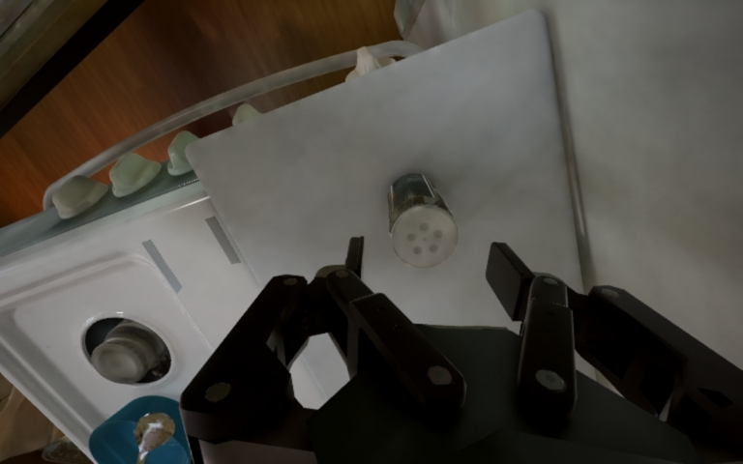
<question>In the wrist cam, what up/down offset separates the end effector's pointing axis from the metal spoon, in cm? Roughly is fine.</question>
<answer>down 27</answer>
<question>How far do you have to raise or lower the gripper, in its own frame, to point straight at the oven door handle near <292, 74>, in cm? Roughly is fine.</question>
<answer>up 10</answer>
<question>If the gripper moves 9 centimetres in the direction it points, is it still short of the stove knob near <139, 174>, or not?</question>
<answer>yes</answer>
